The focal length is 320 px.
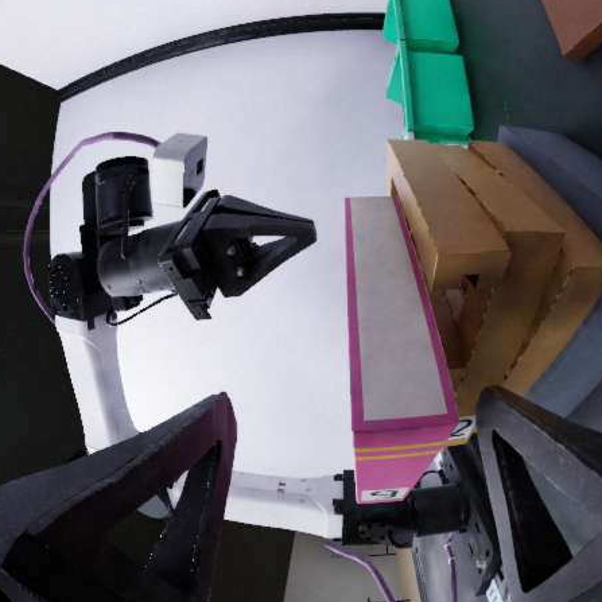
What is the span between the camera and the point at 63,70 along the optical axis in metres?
0.501

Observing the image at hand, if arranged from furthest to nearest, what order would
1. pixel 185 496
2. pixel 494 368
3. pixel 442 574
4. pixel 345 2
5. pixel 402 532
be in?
pixel 345 2
pixel 442 574
pixel 402 532
pixel 494 368
pixel 185 496

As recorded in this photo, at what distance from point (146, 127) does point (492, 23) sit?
668 mm

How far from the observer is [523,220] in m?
0.084

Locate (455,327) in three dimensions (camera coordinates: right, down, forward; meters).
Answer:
(0.071, 0.013, 0.136)

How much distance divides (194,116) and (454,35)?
50.9 cm

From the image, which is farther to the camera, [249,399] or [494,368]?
[249,399]

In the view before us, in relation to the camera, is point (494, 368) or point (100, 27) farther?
point (100, 27)

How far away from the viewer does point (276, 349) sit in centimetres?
62.1

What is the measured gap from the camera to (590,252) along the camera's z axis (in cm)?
7.7

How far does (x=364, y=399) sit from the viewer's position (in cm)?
7.4

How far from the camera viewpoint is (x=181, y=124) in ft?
1.868

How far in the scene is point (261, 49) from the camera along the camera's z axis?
0.517m

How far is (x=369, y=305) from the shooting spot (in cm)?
9.5

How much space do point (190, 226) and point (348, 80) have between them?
0.494 metres

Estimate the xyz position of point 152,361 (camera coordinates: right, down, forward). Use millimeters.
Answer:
(-339, 138, 672)

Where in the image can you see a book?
(411, 437)

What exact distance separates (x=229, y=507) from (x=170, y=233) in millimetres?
285
